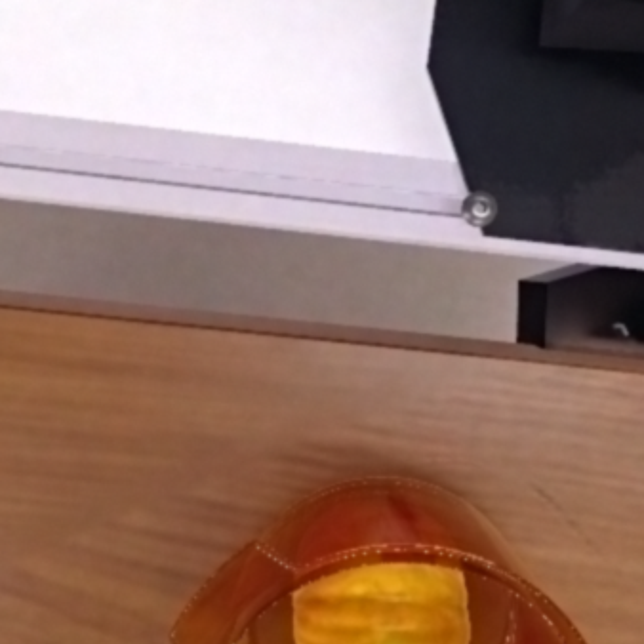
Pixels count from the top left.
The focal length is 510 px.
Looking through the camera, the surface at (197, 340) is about fourteen centimetres away.
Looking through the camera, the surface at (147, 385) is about fourteen centimetres away.
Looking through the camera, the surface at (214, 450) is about fourteen centimetres away.
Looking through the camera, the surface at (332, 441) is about fourteen centimetres away.
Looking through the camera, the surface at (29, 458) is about fourteen centimetres away.
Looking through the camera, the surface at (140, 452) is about fourteen centimetres away.
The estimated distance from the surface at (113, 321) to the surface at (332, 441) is seven centimetres.
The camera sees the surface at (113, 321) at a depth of fourteen centimetres.
